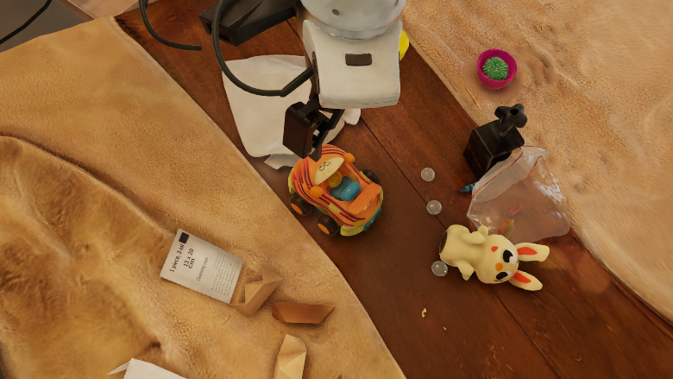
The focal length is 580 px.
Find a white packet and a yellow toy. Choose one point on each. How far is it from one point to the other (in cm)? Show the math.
White packet: at (193, 260), depth ~ 66.7 cm
Yellow toy: at (456, 244), depth ~ 69.9 cm
Gap across the image ~ 30.5 cm
Depth gap = 69.9 - 66.7 = 3.2 cm
Distance = sqrt(gap across the image**2 + depth gap**2) = sqrt(30.5**2 + 3.2**2) = 30.7 cm
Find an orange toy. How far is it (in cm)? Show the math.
Position in the image: (333, 182)
Edge pixels: (296, 162), (373, 221)
Apparent size = sqrt((373 - 296)**2 + (221 - 162)**2) = 97 px
Actual size ~ 11.9 cm
Distance = focal length * actual size / apparent size = 580 * 11.9 / 97 = 71.2 cm
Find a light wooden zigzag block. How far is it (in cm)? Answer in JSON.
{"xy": [288, 365], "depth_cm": 62.4}
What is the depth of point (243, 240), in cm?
70.1
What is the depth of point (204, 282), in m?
0.67
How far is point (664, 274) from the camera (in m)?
0.77
